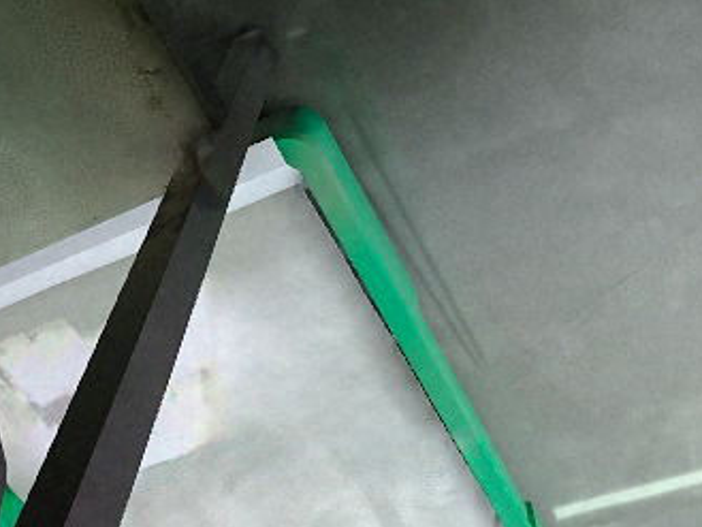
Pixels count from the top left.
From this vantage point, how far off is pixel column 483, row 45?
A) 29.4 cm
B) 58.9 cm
B) 58.9 cm

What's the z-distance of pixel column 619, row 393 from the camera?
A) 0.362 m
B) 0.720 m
B) 0.720 m

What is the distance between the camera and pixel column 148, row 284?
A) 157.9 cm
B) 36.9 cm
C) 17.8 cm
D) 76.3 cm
B) 36.9 cm

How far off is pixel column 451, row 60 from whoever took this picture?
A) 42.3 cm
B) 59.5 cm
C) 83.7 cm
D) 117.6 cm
B) 59.5 cm

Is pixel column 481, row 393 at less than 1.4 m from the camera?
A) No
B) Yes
B) Yes

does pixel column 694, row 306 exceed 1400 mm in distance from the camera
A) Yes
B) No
B) No

